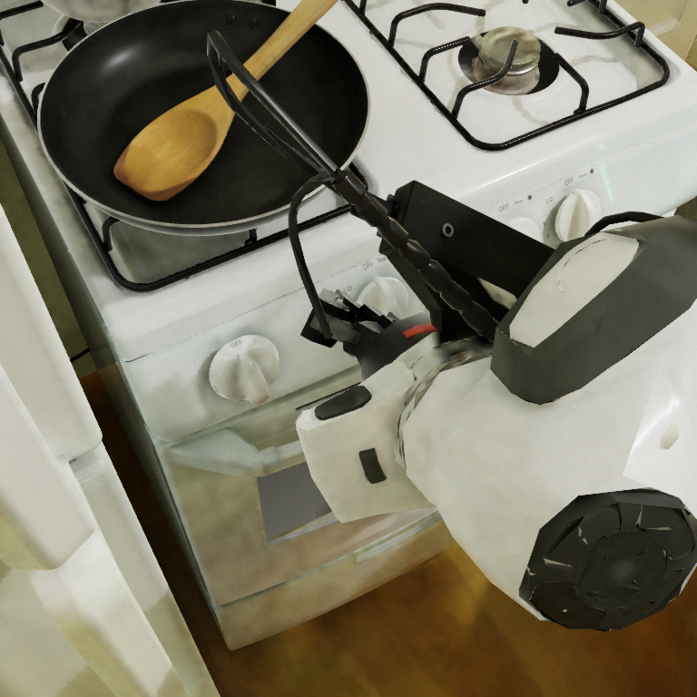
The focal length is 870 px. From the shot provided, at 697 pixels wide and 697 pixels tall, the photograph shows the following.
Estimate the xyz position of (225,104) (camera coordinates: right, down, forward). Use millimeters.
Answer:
(-101, -201, 717)

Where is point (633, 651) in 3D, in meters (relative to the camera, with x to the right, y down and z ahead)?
(0.474, 0.504, 1.451)

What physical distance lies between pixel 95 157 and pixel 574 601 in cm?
54.6

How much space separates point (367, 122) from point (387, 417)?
0.327 meters

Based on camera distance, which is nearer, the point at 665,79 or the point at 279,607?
the point at 665,79

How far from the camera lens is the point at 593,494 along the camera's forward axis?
323 millimetres

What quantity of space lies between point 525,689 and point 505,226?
3.747 feet

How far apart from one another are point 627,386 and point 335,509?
0.613 feet

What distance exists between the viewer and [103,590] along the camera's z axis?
334 mm

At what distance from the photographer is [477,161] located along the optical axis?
76.7 centimetres

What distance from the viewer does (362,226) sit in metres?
0.726

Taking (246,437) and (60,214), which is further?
(246,437)

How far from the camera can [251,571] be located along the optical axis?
110.6 cm

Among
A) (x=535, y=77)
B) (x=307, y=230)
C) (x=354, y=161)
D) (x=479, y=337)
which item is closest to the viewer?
(x=479, y=337)

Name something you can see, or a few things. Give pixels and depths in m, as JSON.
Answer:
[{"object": "stove grate", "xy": [427, 93], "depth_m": 0.814}, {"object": "knob", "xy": [230, 372], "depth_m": 0.698}, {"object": "wooden spoon", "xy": [181, 142], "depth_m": 0.718}]

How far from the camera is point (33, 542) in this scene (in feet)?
0.894

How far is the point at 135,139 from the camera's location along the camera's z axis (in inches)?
28.09

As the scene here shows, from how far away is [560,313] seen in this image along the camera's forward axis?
0.368 meters
